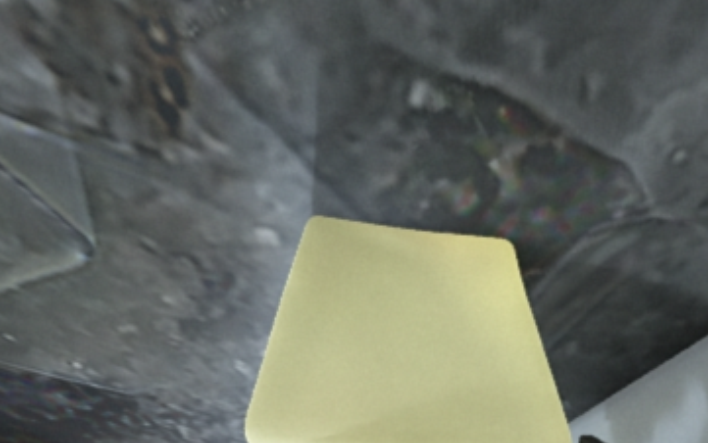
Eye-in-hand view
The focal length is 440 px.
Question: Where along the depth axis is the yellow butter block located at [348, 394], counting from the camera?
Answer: It's about 92mm away.

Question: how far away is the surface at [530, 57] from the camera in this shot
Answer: Depth: 119mm.

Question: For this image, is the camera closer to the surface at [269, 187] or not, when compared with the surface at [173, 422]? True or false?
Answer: true

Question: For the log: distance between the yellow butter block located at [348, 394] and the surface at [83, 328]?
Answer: Around 170mm, point to point.

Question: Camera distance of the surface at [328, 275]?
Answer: Depth: 127mm.

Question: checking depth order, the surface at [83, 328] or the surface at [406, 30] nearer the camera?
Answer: Pretty sure it's the surface at [406, 30].

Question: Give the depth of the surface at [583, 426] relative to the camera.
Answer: Around 187mm.

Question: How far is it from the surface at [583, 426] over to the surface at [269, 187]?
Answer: About 183mm.

